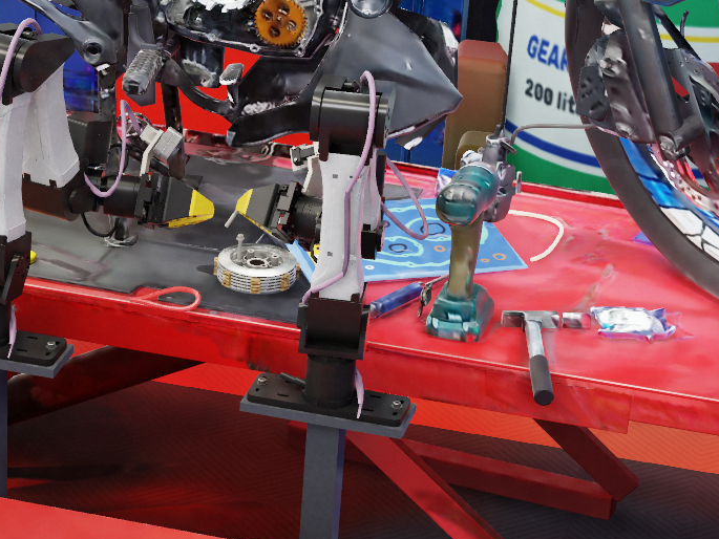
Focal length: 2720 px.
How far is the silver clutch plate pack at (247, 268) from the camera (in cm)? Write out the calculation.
Actual span ≈ 11.7 cm
Edges: (214, 268), (298, 268)
Apparent span = 298 - 214 = 84 px
Distance = focal length · actual span / apparent span = 2720 · 11.7 / 84 = 378.9 cm
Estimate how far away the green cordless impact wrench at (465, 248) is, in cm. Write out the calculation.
Actual span ≈ 23.7 cm
Edges: (458, 340), (473, 162)
Apparent span = √((473 - 458)² + (340 - 162)²) = 179 px
Distance = focal length · actual span / apparent span = 2720 · 23.7 / 179 = 360.1 cm
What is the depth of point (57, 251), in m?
3.804
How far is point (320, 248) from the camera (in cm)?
333.3
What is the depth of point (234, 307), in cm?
367.6
